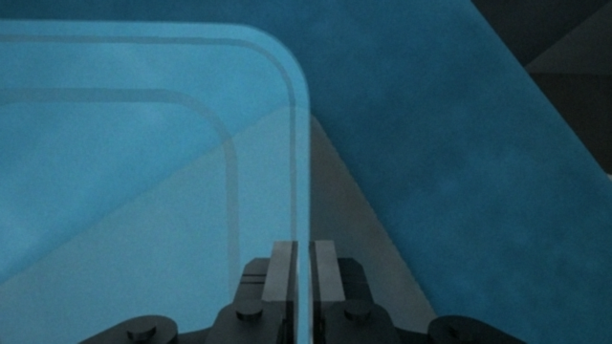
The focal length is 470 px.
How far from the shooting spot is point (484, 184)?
0.619 feet

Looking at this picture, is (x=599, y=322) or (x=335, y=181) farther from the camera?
(x=599, y=322)

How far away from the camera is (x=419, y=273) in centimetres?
19.6

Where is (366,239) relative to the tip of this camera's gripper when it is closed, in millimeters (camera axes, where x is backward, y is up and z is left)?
(-62, 3, -25)

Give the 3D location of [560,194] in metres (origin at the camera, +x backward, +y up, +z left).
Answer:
(-0.191, -0.009, -0.104)

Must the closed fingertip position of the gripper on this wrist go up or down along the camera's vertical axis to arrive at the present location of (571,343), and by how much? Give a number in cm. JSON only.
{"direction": "down", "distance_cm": 4.5}

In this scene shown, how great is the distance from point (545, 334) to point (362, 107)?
129mm

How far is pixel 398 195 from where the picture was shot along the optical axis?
18.8cm

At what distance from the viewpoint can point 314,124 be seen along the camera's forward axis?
17.8 centimetres

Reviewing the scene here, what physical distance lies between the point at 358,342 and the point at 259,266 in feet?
0.154

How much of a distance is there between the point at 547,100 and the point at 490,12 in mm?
604

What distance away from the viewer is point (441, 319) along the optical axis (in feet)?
0.282

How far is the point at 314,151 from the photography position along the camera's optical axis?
0.180m

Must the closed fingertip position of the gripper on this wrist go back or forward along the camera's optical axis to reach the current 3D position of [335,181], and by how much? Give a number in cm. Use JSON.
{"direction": "forward", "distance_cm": 5.7}

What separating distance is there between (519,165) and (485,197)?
0.72 inches

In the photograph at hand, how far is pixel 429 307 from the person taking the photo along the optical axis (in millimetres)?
197

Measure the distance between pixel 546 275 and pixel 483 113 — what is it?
0.076 metres

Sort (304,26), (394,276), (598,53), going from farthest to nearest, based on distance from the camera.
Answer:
(598,53) → (394,276) → (304,26)

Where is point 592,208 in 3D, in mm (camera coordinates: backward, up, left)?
(-193, -15, -118)

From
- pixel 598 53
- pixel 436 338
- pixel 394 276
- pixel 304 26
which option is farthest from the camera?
pixel 598 53

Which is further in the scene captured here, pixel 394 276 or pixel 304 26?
pixel 394 276

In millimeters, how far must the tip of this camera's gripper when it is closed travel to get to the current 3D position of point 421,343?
45

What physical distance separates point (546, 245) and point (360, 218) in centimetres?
8.0

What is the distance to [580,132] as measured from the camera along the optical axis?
505 mm

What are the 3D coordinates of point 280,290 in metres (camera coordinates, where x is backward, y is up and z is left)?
(-0.099, -0.025, 0.005)

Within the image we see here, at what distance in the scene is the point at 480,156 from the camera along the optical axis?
18.6 centimetres

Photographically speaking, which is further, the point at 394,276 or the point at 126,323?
the point at 394,276
